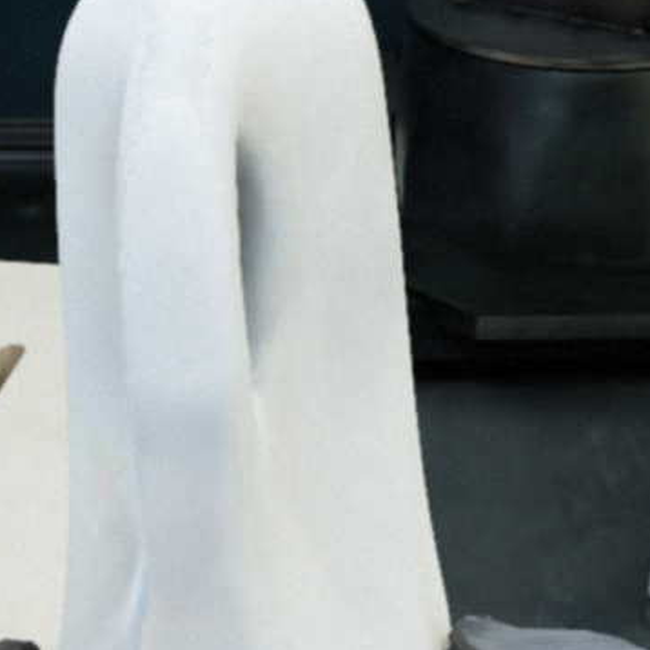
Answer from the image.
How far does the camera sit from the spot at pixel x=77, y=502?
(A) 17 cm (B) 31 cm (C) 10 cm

(C) 10 cm

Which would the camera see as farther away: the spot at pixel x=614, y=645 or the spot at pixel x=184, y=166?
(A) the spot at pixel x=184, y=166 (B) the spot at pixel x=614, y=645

(B) the spot at pixel x=614, y=645

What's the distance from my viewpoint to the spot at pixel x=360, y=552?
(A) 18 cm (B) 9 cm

(B) 9 cm

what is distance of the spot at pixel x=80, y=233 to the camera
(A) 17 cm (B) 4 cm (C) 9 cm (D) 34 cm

(C) 9 cm

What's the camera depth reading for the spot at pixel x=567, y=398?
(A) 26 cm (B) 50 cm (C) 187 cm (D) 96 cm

(B) 50 cm

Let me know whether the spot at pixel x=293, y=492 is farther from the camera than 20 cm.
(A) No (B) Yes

(A) No

